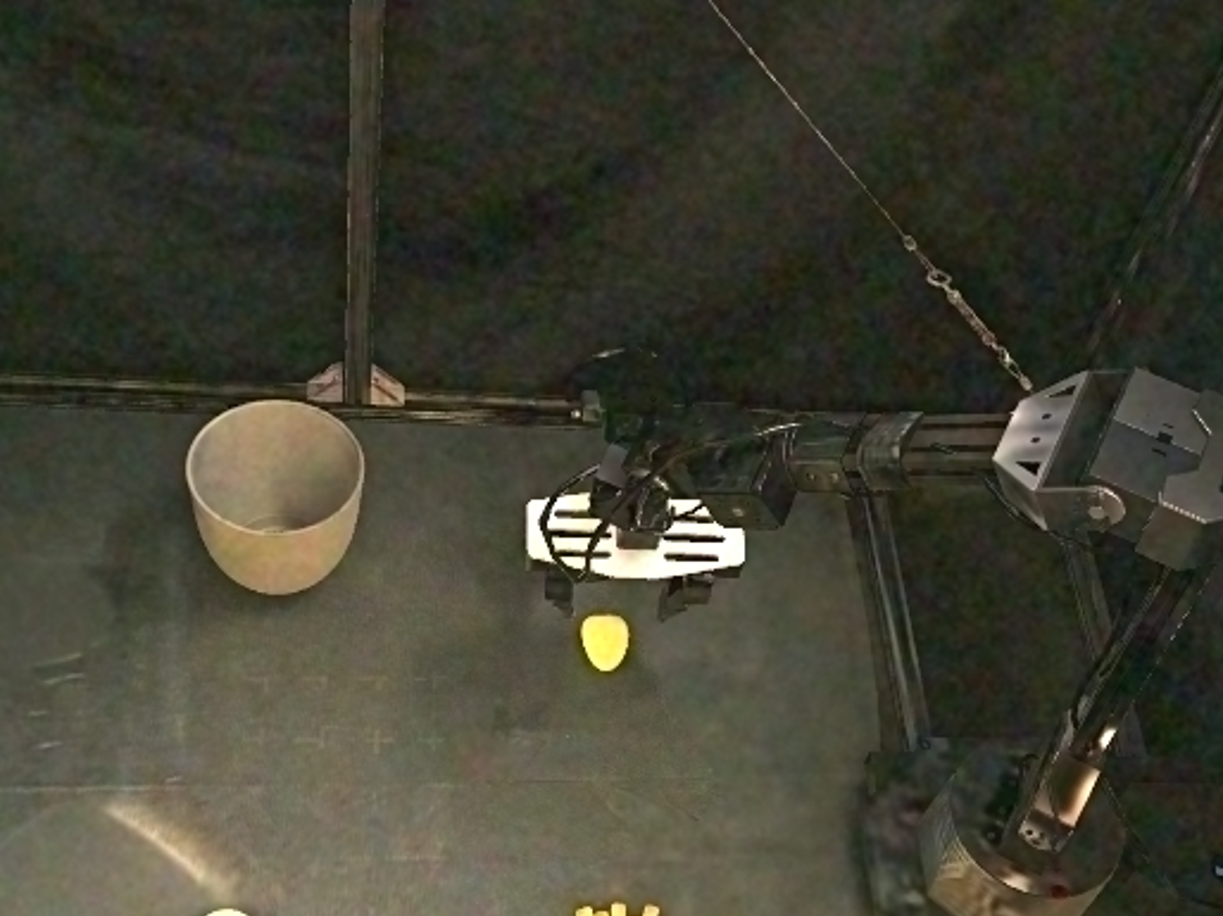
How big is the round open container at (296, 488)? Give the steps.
Real span ≈ 14.3 cm
Edge pixels: (274, 399), (274, 594)
Span in the image = 594 - 399 = 195 px
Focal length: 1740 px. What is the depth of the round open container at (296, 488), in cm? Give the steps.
Distance = focal length * real span / span in the image = 1740 * 14.3 / 195 = 127.6 cm
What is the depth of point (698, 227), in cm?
132.1
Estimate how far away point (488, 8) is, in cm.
114.5
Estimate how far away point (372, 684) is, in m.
1.278
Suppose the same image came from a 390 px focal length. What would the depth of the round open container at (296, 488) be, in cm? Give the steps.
Distance = focal length * real span / span in the image = 390 * 14.3 / 195 = 28.6 cm
